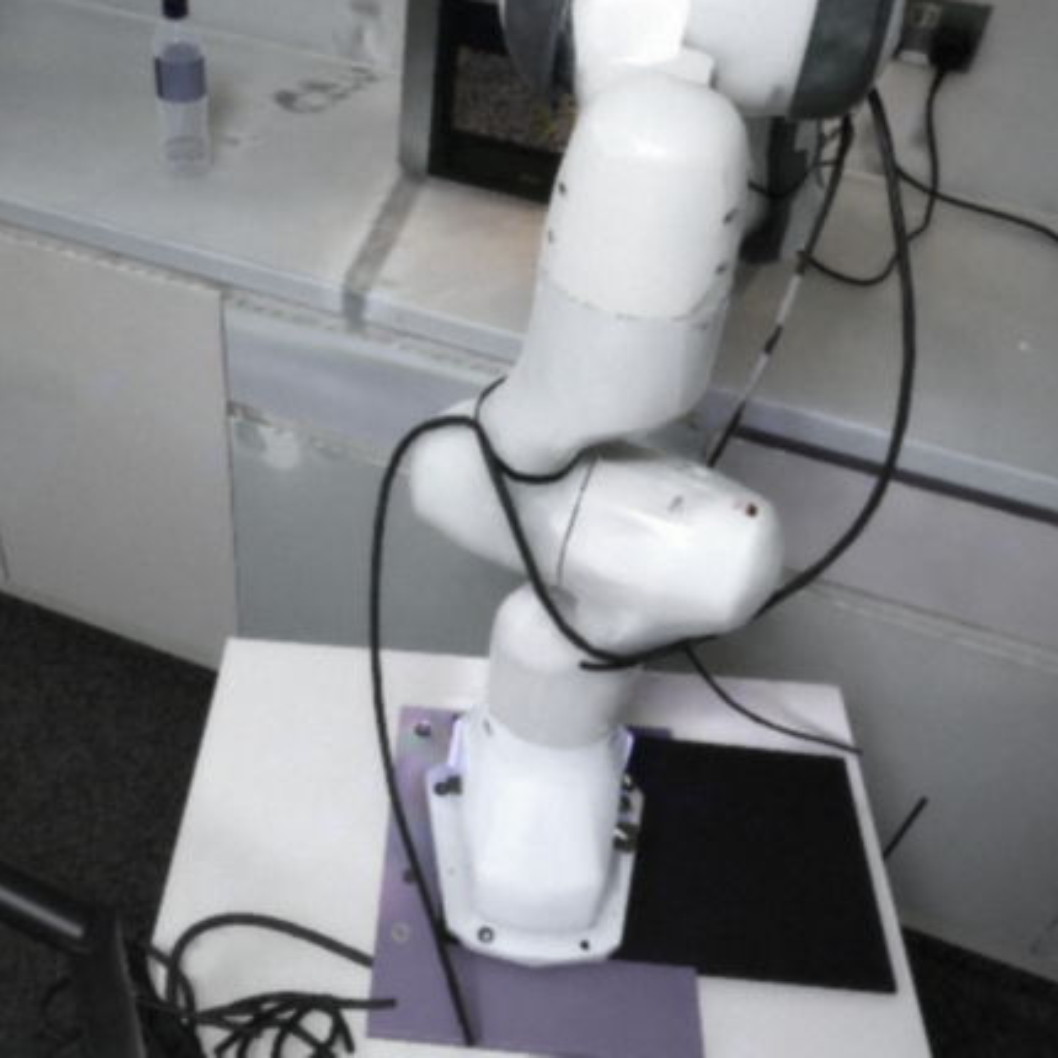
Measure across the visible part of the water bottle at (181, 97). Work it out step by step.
Physical size ~ 19.2 cm
Endpoints: (176, 20), (186, 174)
Apparent size = sqrt((186 - 176)**2 + (174 - 20)**2) = 154 px
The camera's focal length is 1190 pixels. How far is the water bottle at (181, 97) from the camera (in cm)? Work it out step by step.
Distance = focal length * physical size / apparent size = 1190 * 19.2 / 154 = 148.4 cm
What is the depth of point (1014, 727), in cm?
139.0
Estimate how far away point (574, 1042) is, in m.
0.875
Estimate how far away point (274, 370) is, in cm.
149.5
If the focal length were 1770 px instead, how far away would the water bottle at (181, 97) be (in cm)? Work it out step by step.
Distance = focal length * physical size / apparent size = 1770 * 19.2 / 154 = 220.7 cm
